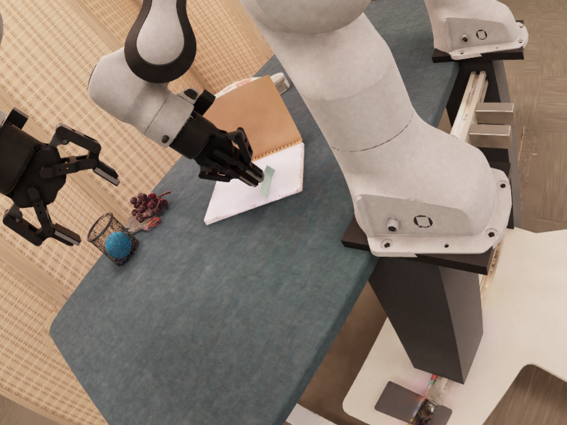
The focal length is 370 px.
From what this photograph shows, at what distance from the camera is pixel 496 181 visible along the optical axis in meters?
0.433

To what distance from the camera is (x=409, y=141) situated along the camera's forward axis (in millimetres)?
387

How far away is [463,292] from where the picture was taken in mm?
576

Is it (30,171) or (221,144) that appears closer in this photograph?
(30,171)

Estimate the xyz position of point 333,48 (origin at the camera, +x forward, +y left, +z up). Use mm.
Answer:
(347, -52, 164)

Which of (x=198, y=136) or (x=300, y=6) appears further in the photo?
(x=198, y=136)

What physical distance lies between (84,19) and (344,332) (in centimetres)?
155.8

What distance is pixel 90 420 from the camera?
125.2cm

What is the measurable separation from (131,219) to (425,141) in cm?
77.1

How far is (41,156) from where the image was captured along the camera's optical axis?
35.3 centimetres

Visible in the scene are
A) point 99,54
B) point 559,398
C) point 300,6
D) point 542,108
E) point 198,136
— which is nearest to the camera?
point 300,6

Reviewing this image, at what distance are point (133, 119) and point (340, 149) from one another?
1.122ft

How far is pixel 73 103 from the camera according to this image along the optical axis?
129.2 cm

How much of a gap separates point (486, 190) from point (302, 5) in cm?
29.3

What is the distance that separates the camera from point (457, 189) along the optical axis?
378mm

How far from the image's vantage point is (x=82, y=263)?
125.0cm

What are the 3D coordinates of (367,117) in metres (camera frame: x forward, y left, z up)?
(0.359, -0.084, 0.095)
